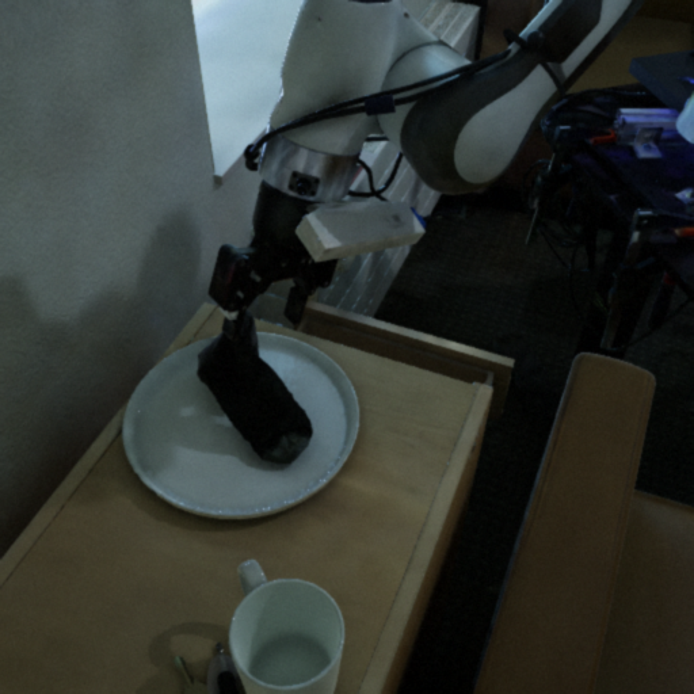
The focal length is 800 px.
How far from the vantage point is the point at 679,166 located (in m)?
1.258

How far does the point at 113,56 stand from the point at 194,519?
0.521m

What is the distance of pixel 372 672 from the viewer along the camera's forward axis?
0.712m

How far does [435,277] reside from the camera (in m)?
2.186

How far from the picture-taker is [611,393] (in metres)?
0.994

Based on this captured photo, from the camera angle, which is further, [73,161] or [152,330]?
[152,330]

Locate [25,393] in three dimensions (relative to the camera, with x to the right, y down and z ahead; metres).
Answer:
(-0.369, 0.054, 0.911)

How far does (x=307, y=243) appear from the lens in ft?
2.202

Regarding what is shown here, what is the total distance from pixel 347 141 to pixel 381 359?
0.359m

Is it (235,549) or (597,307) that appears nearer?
(235,549)

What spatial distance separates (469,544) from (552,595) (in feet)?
2.688

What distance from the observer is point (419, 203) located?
6.456 feet

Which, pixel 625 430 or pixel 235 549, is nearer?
pixel 235 549

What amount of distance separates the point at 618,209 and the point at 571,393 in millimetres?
363

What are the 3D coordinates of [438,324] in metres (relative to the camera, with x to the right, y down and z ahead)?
(0.237, -0.058, 2.057)

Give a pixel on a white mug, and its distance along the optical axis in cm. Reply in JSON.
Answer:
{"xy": [297, 641], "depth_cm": 72.4}

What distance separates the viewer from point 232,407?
0.850 m

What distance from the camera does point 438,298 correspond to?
6.971 feet

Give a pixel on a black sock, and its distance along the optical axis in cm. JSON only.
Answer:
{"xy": [290, 434], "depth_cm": 85.1}
